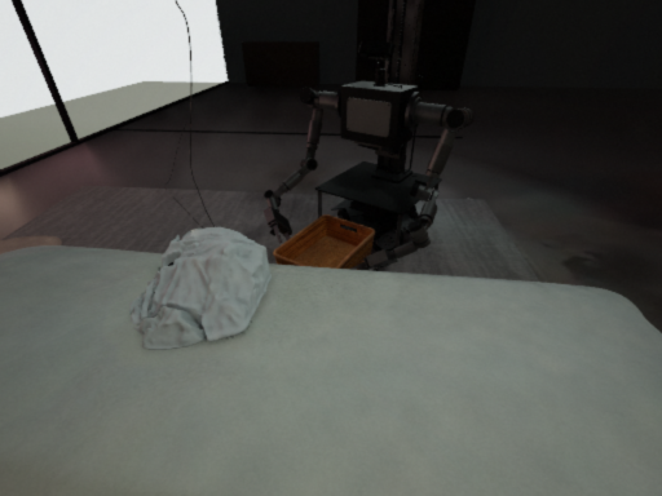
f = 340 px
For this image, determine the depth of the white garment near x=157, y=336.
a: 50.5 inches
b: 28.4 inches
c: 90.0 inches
b
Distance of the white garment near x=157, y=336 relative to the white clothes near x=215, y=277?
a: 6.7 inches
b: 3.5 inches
a
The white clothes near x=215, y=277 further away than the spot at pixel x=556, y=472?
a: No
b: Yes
b
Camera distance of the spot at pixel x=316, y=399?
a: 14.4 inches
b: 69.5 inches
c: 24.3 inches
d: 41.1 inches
c
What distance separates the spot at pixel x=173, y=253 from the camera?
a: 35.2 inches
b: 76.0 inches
a
